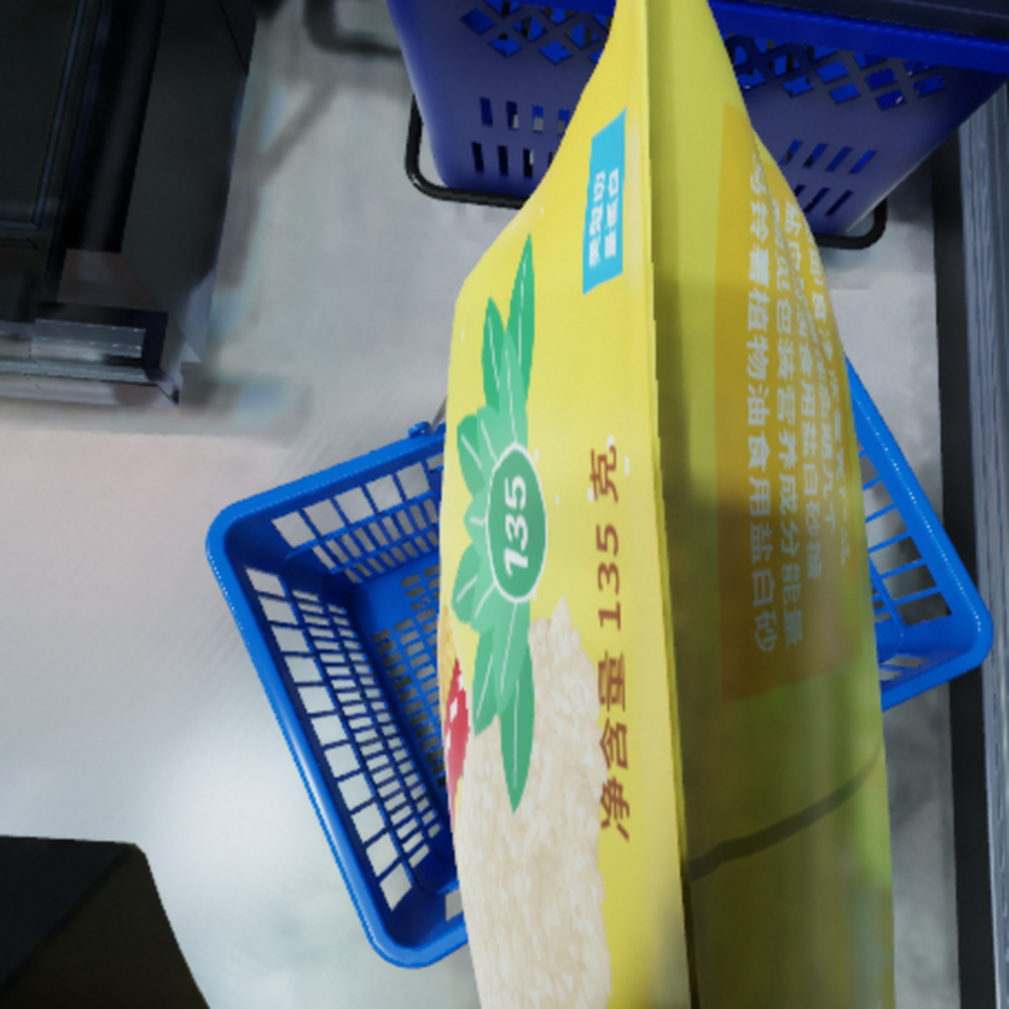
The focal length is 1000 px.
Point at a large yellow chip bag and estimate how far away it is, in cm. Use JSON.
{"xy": [698, 420], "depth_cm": 10.8}
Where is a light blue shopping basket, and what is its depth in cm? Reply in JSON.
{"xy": [235, 548], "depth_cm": 58.2}
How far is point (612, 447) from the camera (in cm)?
10.3
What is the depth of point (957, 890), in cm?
76.4
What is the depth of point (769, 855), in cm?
11.5
